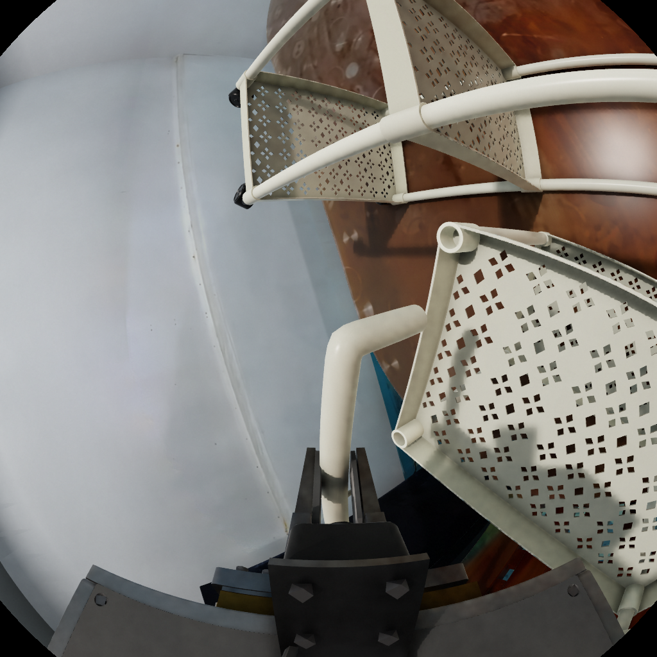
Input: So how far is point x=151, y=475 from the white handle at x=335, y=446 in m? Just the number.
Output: 1.443
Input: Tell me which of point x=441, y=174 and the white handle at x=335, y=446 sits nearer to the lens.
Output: white handle at x=335, y=446
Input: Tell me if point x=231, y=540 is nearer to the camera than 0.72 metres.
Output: No
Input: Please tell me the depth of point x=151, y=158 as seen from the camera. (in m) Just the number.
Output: 1.293
